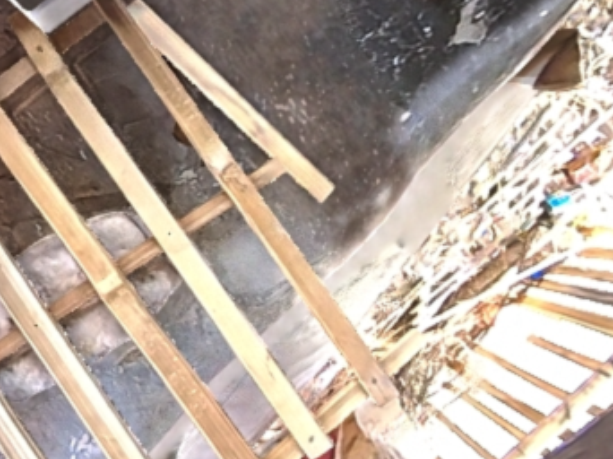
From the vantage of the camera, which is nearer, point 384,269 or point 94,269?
point 94,269

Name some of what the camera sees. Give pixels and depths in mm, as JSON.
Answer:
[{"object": "loose bamboo strip", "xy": [260, 137], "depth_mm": 576}]

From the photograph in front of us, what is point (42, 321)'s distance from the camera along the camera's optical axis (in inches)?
17.11

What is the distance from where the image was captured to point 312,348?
3.099ft

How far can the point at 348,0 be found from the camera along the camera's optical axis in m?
0.592

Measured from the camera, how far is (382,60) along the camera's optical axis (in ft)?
2.013

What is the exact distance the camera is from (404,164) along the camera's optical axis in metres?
0.656

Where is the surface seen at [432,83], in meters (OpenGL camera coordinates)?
(0.148, 0.181, -0.638)

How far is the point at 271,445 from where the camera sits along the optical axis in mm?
1180

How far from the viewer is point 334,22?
59.0cm

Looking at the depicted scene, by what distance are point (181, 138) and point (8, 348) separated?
0.280 metres

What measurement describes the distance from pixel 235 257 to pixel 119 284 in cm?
17.0

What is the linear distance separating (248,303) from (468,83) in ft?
1.290

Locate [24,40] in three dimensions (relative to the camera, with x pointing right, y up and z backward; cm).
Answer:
(-27.4, 18.3, -44.1)

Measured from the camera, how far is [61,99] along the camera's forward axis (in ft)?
1.470

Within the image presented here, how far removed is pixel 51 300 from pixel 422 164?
49.2 centimetres
